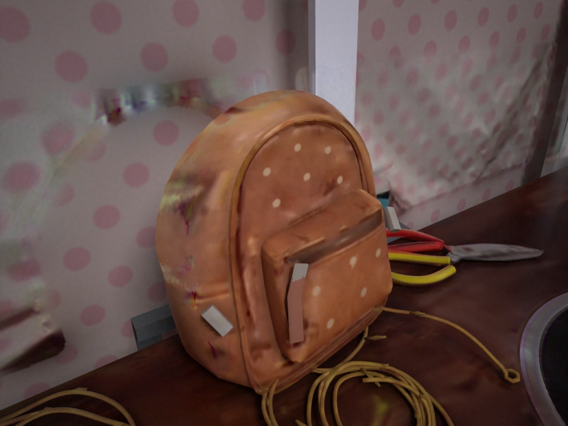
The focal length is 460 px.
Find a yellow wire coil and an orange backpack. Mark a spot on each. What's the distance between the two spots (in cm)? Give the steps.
Yellow wire coil: at (413, 388), depth ≈ 34.6 cm
Orange backpack: at (277, 199), depth ≈ 34.0 cm
Offset across the image ≈ 17.5 cm
Depth offset = 34.6 - 34.0 = 0.6 cm
Distance = √(offset across the image² + depth offset²) = √(17.5² + 0.6²) = 17.5 cm
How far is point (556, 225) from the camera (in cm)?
58.2
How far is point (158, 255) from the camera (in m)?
0.329
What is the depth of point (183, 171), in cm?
32.8
